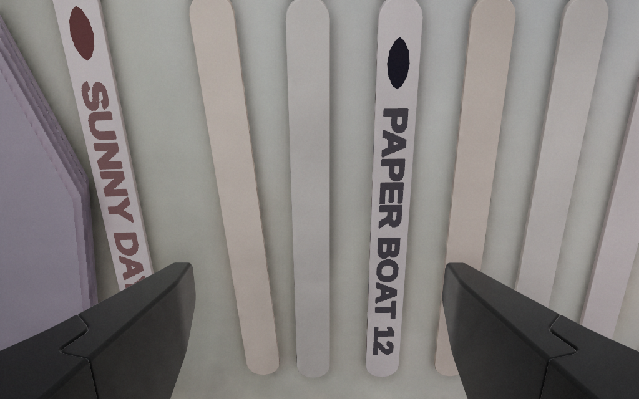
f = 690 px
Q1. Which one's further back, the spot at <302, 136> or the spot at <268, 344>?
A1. the spot at <268, 344>

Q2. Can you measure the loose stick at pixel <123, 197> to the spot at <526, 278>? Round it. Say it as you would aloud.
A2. eleven centimetres

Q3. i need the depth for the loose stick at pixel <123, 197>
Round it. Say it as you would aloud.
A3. seventeen centimetres

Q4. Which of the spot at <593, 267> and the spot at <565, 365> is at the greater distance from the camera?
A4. the spot at <593, 267>

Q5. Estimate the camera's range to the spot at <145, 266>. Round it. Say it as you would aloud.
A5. eighteen centimetres

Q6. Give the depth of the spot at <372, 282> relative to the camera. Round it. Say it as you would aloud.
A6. nineteen centimetres

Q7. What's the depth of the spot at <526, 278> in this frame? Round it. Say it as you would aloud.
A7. nineteen centimetres

